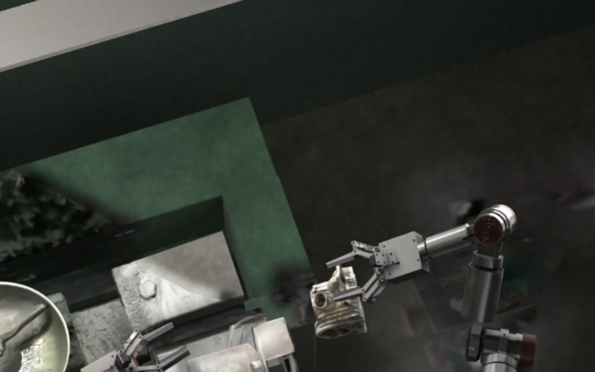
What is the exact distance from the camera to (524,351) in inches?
173.75

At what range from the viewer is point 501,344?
441.2cm

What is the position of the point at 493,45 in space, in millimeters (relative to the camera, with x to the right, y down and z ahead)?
(546, -392, 6106)

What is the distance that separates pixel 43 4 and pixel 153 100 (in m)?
1.399

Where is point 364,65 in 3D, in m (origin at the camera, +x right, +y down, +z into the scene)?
(0.181, -0.326, 5.950)

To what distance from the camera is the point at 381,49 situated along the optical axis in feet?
19.331

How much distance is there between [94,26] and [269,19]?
4.094 feet

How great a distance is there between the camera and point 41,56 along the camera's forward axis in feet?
14.082

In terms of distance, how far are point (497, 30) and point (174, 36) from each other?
104.4 centimetres

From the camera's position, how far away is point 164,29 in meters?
5.374

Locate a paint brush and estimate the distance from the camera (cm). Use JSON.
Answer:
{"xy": [16, 329], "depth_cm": 479.4}

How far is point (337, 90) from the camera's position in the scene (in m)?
6.040

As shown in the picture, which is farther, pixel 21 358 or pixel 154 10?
pixel 21 358

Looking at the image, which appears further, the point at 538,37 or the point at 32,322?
the point at 538,37

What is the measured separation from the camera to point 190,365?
4549 mm

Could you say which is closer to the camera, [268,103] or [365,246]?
[365,246]

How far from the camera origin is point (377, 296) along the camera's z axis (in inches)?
175.29

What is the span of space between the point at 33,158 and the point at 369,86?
3.157ft
